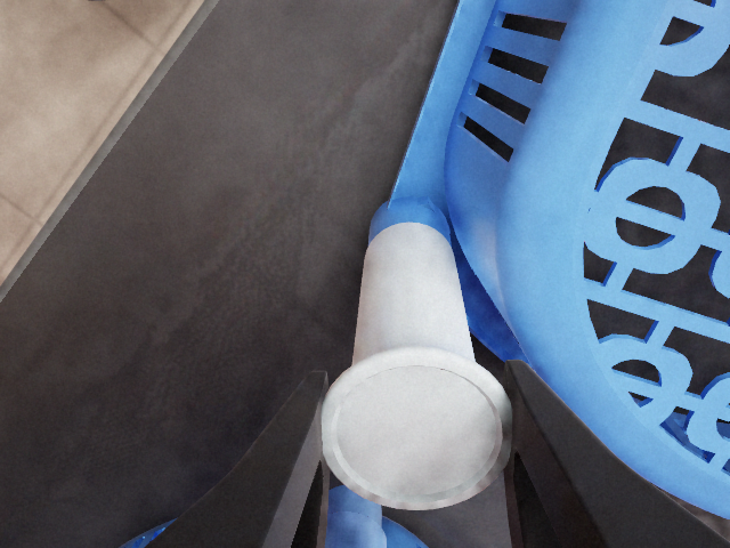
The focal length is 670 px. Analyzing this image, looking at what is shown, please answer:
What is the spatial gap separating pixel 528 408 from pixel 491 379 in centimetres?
1.0

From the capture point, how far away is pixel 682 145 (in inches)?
4.37

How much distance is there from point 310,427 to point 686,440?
134 mm

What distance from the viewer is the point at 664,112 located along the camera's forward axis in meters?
0.109

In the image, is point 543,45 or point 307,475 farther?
point 543,45

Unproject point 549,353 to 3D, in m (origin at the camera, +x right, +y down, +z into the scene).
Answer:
(0.036, 0.016, 0.131)

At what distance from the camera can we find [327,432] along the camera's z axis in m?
0.105

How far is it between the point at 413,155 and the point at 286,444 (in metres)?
0.103

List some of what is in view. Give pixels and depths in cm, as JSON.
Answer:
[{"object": "blue plastic tray", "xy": [605, 47], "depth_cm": 10.6}, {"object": "white plastic cylinder", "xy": [423, 438], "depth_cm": 10.6}]

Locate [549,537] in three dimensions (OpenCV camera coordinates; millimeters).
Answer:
(27, 38, 97)

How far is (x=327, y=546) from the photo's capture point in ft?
0.546

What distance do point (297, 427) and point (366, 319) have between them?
3.7 cm

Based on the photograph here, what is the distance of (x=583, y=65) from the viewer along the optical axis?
0.109m

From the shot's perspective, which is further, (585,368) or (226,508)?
(585,368)

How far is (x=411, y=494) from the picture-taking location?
0.364 ft

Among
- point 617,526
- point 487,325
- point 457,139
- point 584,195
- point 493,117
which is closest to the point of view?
point 617,526

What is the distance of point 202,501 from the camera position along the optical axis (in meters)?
0.075

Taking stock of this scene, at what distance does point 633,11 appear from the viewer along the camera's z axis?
0.103 m
